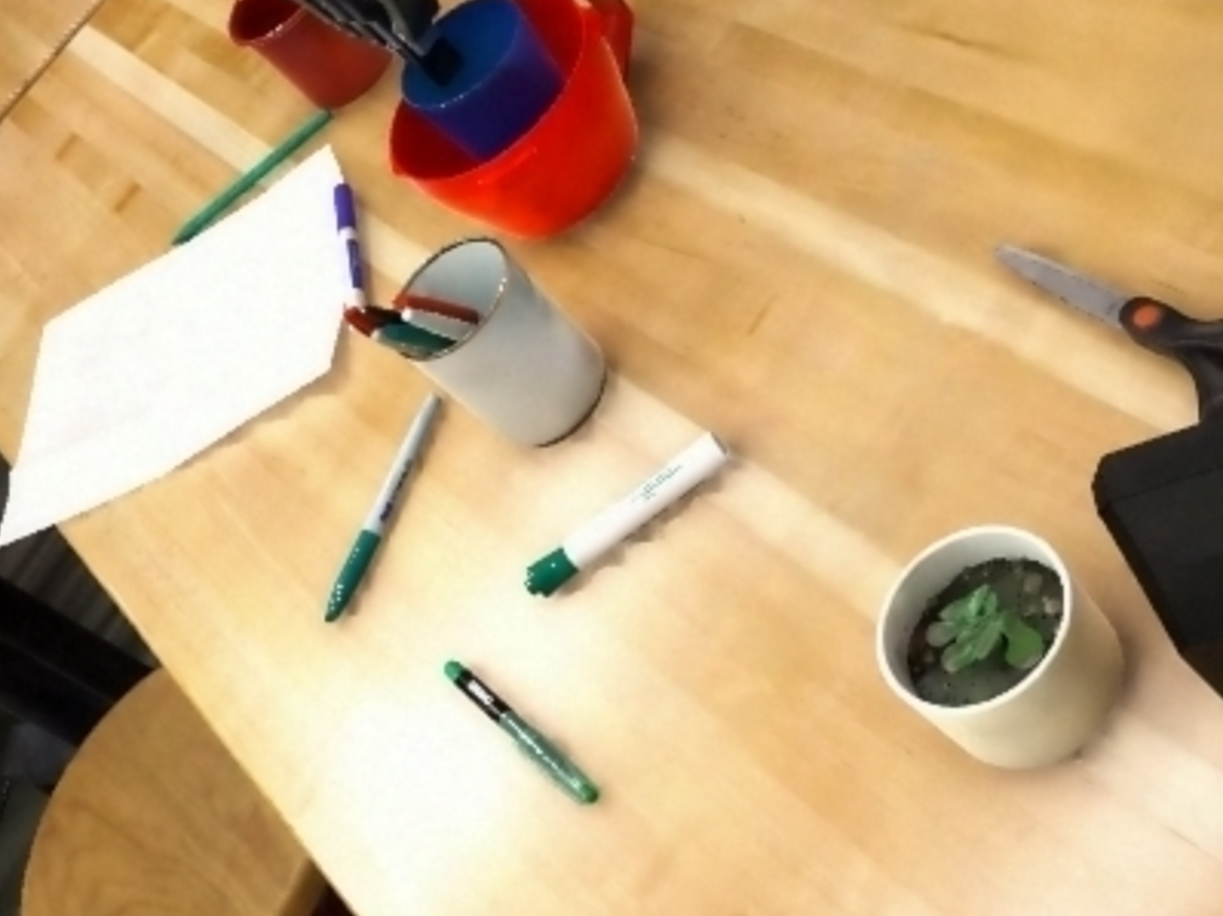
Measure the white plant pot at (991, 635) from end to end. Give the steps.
Real span ≈ 9.4 cm
Endpoints: (913, 559), (1090, 736)
Span in pixels = sqrt((1090 - 913)^2 + (736 - 559)^2) = 250 px
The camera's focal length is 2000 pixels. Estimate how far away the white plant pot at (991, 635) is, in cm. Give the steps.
Depth = focal length * real span / span in pixels = 2000 * 9.4 / 250 = 75.2 cm
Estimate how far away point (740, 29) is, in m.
1.15
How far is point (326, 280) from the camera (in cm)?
126.1
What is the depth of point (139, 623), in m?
1.18
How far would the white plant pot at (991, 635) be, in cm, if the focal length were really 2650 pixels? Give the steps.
Depth = focal length * real span / span in pixels = 2650 * 9.4 / 250 = 99.6 cm
